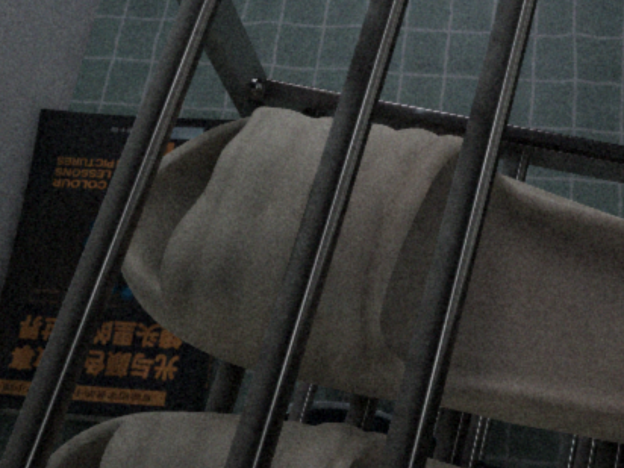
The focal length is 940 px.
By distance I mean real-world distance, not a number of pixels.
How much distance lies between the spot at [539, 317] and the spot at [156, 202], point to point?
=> 16.9 centimetres
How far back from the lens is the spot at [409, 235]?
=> 38.9 centimetres
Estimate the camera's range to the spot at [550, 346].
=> 36.2 centimetres
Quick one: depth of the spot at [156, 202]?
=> 41.2 centimetres
